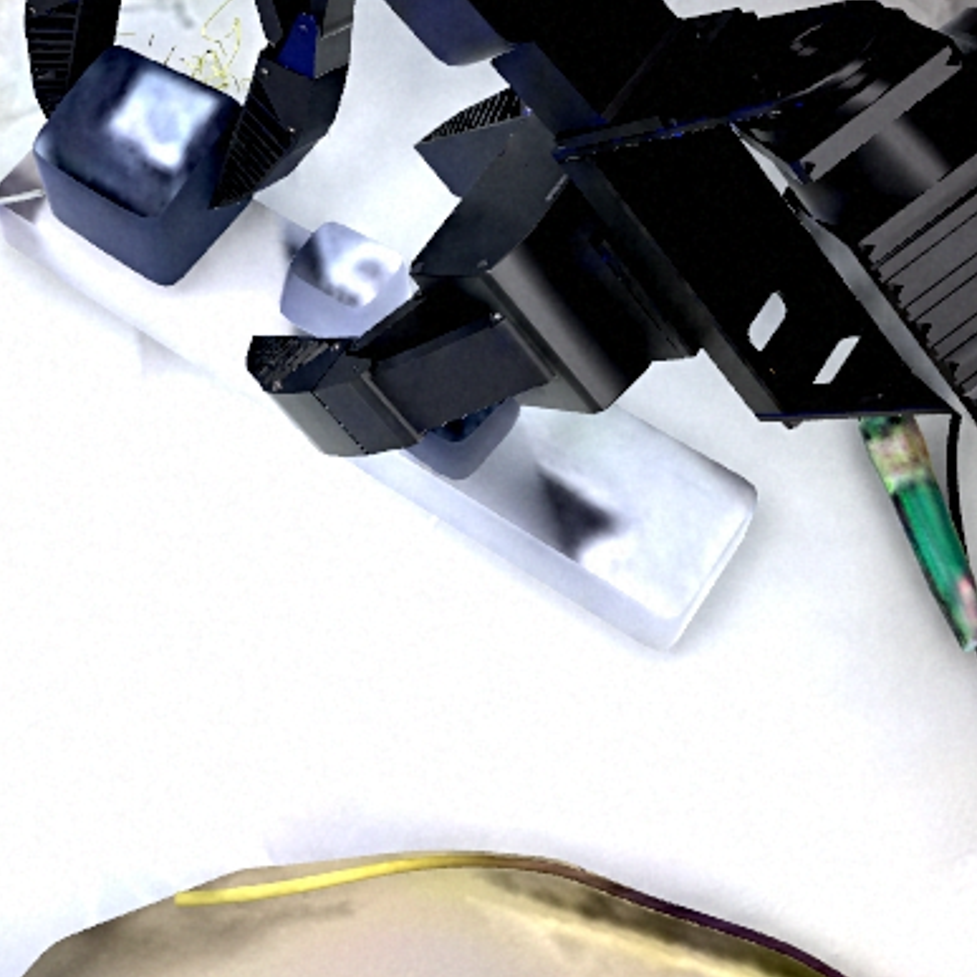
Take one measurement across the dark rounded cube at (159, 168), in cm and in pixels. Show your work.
Physical span ≈ 7.7 cm
Edges: (61, 103), (235, 219)
Apparent span = sqrt((235 - 61)^2 + (219 - 103)^2) = 209 px
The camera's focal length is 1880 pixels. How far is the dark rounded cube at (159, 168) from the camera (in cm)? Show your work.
Depth = focal length * physical span / apparent span = 1880 * 7.7 / 209 = 69.3 cm
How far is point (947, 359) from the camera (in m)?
0.414
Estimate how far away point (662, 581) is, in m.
0.607
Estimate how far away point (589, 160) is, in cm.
45.5
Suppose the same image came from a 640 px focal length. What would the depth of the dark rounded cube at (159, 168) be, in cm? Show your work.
Depth = focal length * physical span / apparent span = 640 * 7.7 / 209 = 23.6 cm
